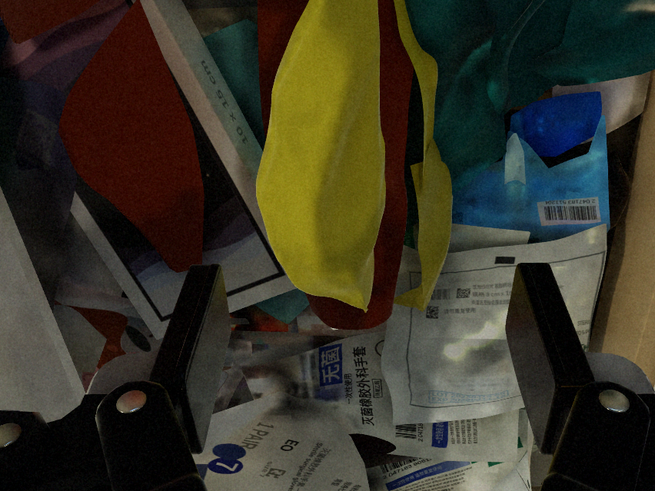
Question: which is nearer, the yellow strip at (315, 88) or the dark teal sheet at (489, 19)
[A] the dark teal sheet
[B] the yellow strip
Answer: B

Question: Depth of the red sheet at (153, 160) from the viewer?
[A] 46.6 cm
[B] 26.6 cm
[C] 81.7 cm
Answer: B

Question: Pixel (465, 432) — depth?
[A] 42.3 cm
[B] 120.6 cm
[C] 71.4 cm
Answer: A

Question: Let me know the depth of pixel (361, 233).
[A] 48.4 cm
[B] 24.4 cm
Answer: B

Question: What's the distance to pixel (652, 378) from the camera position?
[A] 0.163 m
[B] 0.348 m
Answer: B

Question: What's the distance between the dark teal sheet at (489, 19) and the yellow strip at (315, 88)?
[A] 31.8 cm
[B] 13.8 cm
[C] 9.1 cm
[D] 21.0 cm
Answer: C

